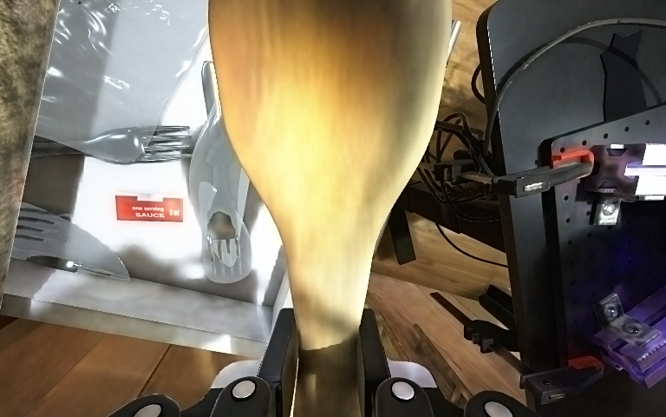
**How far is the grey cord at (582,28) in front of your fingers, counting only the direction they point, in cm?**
15.5

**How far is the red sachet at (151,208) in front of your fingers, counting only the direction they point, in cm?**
12.8

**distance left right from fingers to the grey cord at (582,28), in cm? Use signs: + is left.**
-22.1

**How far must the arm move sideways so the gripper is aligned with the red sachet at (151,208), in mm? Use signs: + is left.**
153

